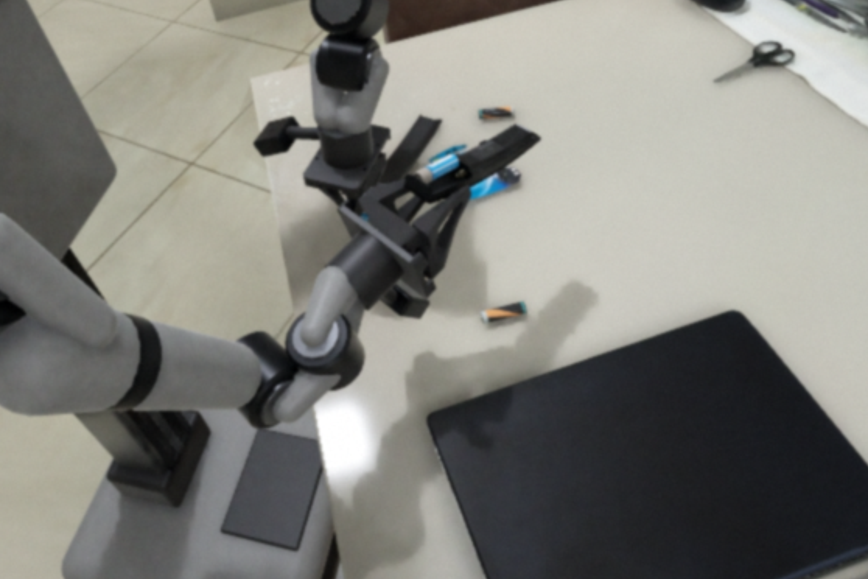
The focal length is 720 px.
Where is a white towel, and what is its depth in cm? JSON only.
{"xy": [833, 56], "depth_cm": 101.0}
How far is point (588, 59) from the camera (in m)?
1.09
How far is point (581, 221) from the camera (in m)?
0.88
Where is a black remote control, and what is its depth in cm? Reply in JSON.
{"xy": [490, 157], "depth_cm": 69.1}
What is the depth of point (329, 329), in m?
0.59
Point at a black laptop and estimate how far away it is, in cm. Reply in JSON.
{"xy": [739, 514], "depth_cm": 60.4}
